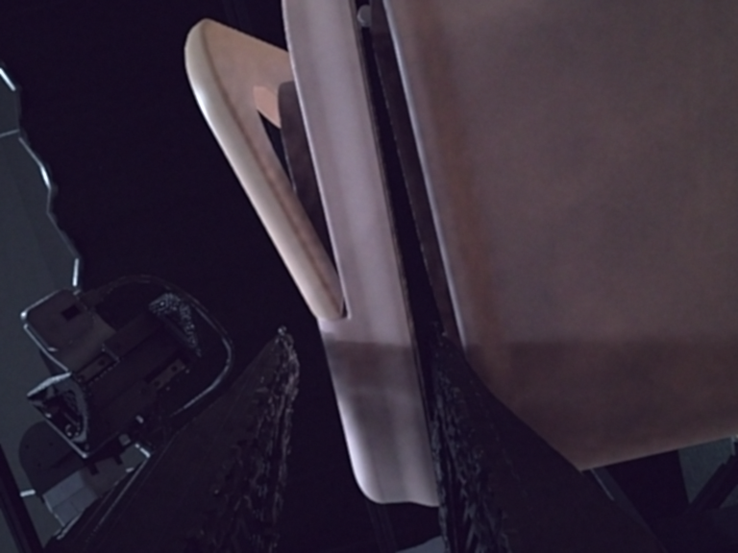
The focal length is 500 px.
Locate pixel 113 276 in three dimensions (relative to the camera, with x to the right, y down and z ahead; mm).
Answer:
(-774, 1, 1520)

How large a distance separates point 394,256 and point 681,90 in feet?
0.229

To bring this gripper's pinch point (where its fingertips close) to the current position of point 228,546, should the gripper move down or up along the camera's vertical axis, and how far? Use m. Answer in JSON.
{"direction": "down", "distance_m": 0.023}

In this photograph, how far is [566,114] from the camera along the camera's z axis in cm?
10.6

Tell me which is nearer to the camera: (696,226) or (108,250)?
(696,226)

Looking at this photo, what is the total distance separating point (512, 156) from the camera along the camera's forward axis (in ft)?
0.358

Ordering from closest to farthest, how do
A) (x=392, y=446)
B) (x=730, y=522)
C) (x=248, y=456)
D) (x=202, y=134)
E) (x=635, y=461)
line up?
(x=248, y=456), (x=392, y=446), (x=730, y=522), (x=202, y=134), (x=635, y=461)

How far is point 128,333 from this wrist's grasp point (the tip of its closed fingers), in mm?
382

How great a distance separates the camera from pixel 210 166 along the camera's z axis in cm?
148.9

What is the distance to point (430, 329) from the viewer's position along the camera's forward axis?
134 mm

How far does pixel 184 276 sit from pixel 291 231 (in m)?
1.522

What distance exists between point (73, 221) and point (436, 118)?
1.651 m

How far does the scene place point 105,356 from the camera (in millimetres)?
449

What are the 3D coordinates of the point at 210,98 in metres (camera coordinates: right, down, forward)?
(-0.034, -0.038, 0.108)

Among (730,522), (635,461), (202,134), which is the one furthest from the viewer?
(635,461)

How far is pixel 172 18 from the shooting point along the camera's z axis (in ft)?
4.694

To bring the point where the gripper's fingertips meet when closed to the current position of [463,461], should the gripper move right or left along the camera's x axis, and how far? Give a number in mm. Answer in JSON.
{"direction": "right", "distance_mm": 20}

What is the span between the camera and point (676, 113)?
107mm

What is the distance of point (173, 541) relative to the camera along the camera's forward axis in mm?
67

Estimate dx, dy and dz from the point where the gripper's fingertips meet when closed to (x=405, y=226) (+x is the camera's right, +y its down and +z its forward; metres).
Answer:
(0.116, -0.179, 1.439)

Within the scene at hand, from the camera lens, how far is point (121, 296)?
1.539 meters

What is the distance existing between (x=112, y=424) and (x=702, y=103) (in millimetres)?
447

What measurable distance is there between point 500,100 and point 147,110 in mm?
1574

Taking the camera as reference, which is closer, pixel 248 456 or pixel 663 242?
pixel 248 456

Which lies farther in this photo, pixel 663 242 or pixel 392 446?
pixel 392 446

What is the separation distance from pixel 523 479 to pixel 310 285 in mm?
66

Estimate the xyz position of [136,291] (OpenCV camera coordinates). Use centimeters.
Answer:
(-71.3, 4.6, 153.9)
